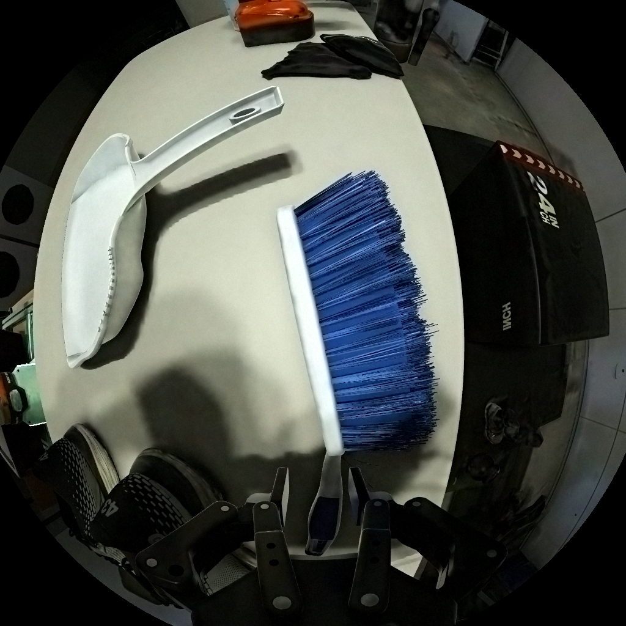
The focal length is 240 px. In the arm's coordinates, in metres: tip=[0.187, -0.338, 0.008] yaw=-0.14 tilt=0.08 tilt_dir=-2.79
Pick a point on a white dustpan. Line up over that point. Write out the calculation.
White dustpan: pixel (91, 247)
Spot straight below the gripper: (320, 456)
Offset right in the image ~ -0.263 m
Offset up in the image ~ 0.185 m
Image right, in the arm's axes = (cos(yaw), sin(yaw)) = (cos(-0.14), sin(-0.14)) = (0.990, -0.140)
Image up, in the arm's axes = (-sin(yaw), cos(yaw)) = (0.140, 0.990)
Move = offset right * image right + offset up * image up = -0.263 * (0.990, -0.140) + 0.185 * (0.140, 0.990) = (-0.234, 0.220) m
Goal = tip + move = (0.187, -0.338) + (-0.234, 0.220) = (-0.047, -0.118) m
Length of the move = sqrt((-0.234)**2 + 0.220**2) = 0.321 m
Lined up before the move (within 0.02 m)? 0.321 >= 0.02, so no
